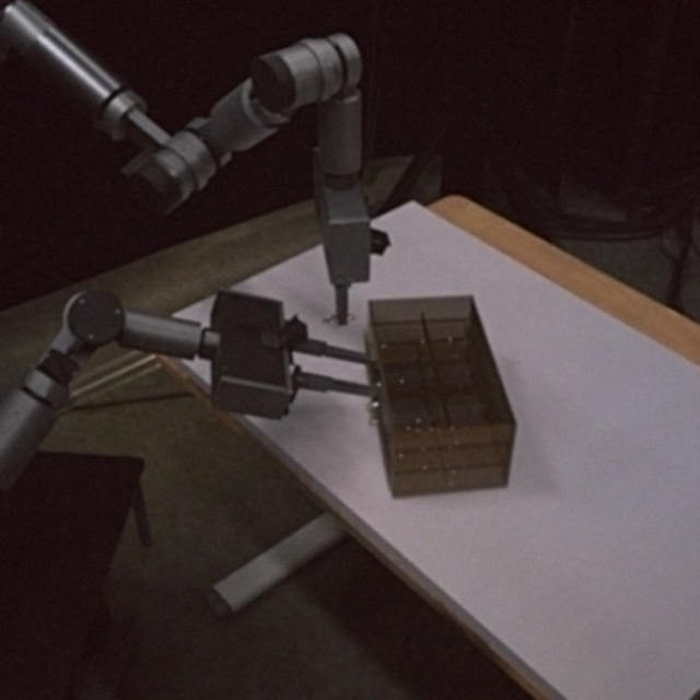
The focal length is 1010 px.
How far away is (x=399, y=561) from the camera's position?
1082mm

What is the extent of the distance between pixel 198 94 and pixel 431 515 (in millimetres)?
1312

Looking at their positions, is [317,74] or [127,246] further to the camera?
[127,246]

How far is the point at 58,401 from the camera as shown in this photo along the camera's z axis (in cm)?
100.5

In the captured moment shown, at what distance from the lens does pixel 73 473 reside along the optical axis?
1.520 m

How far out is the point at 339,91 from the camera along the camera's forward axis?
39.40 inches

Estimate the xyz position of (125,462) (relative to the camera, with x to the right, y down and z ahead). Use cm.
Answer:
(-34.2, 17.1, 153.8)

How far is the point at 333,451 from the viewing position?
1.188 meters

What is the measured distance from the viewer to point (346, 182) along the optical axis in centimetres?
106.2

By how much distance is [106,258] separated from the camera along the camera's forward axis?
7.395 ft

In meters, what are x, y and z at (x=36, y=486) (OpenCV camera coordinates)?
(-0.465, 0.202, 1.500)

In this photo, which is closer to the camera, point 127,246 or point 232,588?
point 232,588

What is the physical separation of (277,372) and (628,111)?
1.832 m

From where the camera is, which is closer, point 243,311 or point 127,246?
point 243,311

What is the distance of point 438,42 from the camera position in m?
2.510

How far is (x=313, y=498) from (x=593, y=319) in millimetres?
476

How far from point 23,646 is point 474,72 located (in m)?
1.671

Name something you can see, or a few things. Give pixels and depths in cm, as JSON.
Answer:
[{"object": "transparent brown box", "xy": [452, 434], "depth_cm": 107.4}]
